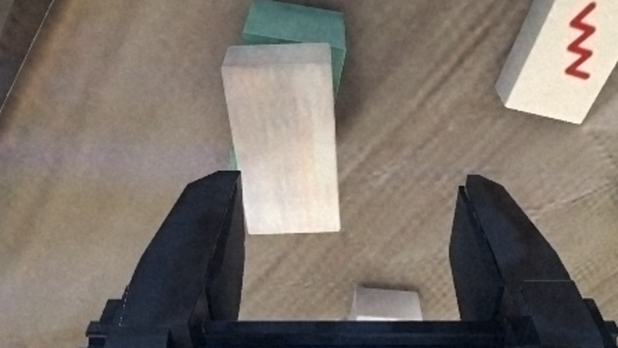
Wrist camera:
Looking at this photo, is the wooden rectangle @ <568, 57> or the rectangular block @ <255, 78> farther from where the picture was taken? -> The wooden rectangle is more distant.
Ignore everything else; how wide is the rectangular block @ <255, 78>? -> I'd put it at 1.2 in.
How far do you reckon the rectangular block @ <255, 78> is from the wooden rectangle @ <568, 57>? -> Estimated: 4.0 in.
